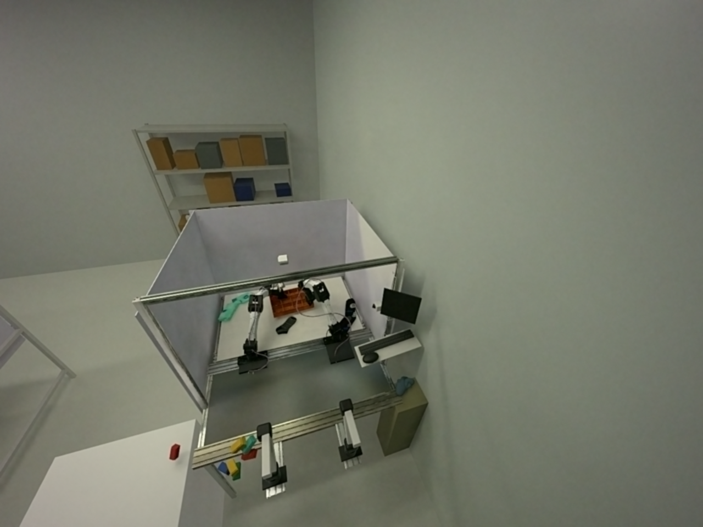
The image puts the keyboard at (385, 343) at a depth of 1.57 metres.
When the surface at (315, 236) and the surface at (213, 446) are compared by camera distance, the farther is the surface at (315, 236).
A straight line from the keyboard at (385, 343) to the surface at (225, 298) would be 1.55 metres long.
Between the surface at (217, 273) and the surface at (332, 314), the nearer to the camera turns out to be the surface at (332, 314).
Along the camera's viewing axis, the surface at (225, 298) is 2.31 metres out.
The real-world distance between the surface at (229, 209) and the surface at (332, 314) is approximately 1.12 metres.
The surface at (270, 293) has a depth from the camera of 2.09 metres.
